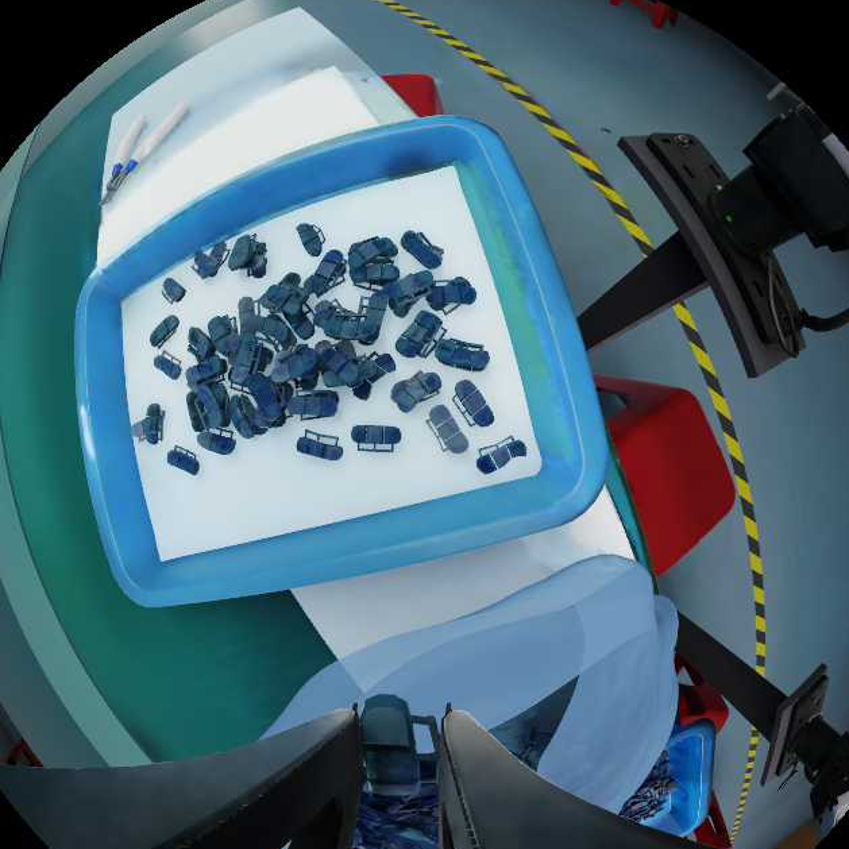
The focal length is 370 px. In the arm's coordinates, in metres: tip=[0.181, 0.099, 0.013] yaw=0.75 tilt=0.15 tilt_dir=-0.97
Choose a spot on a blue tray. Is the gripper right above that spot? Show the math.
Blue tray: at (571, 400)
Going straight down, the gripper lands at: (412, 652)
Gap right in the image ≈ 0.071 m
Gap up in the image ≈ 0.076 m
Image right, in the arm's axes = (cos(yaw), sin(yaw)) = (cos(0.75), sin(0.75)) = (0.732, 0.682)
Image up, in the arm's axes = (-sin(yaw), cos(yaw)) = (-0.682, 0.732)
Move = gap right · image right + gap up · image up = 0.071 · (0.732, 0.682) + 0.076 · (-0.682, 0.732) = (0.000, 0.104) m
New position = tip + move = (0.181, 0.099) + (0.000, 0.104) = (0.181, 0.203) m
Distance to move = √(0.000² + 0.104²) = 0.104 m
Lined up (within 0.02 m)? 0.104 ≥ 0.02, so no
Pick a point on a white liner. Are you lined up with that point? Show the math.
White liner: at (348, 487)
Going straight down, the gripper lands at: (412, 652)
Gap right in the image ≈ -0.046 m
Gap up in the image ≈ 0.029 m
Image right, in the arm's axes = (cos(yaw), sin(yaw)) = (cos(0.75), sin(0.75)) = (0.732, 0.682)
Image up, in the arm's axes = (-sin(yaw), cos(yaw)) = (-0.682, 0.732)
Move = gap right · image right + gap up · image up = -0.046 · (0.732, 0.682) + 0.029 · (-0.682, 0.732) = (-0.053, -0.010) m
New position = tip + move = (0.181, 0.099) + (-0.053, -0.010) = (0.128, 0.089) m
Distance to move = √((-0.053)² + (-0.010)²) = 0.054 m
Lined up (within 0.02 m)? 0.054 ≥ 0.02, so no
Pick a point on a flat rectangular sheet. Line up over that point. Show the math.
Flat rectangular sheet: at (357, 76)
Going straight down, the gripper lands at: (412, 652)
Gap right in the image ≈ -0.066 m
Gap up in the image ≈ 0.395 m
Image right, in the arm's axes = (cos(yaw), sin(yaw)) = (cos(0.75), sin(0.75)) = (0.732, 0.682)
Image up, in the arm's axes = (-sin(yaw), cos(yaw)) = (-0.682, 0.732)
Move = gap right · image right + gap up · image up = -0.066 · (0.732, 0.682) + 0.395 · (-0.682, 0.732) = (-0.318, 0.244) m
New position = tip + move = (0.181, 0.099) + (-0.318, 0.244) = (-0.137, 0.343) m
Distance to move = √((-0.318)² + 0.244²) = 0.401 m
Lined up before the move (within 0.02 m)? 0.401 ≥ 0.02, so no
